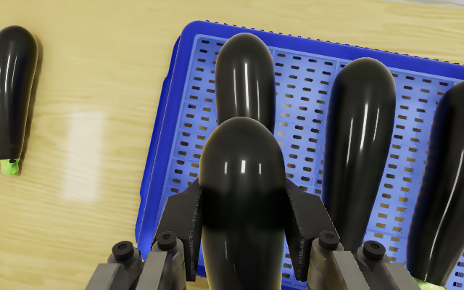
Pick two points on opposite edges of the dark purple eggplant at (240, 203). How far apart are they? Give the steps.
Physical size: about 3.6 cm
Edge pixels: (202, 203), (284, 203)
Apparent size = 284 - 202 = 82 px
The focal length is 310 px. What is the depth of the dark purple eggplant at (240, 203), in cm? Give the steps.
Distance = focal length * physical size / apparent size = 310 * 3.6 / 82 = 13.6 cm
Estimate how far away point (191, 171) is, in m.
0.237
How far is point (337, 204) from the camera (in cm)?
19.4
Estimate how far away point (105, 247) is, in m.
0.348
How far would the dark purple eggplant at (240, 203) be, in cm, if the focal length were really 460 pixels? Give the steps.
Distance = focal length * physical size / apparent size = 460 * 3.6 / 82 = 20.2 cm
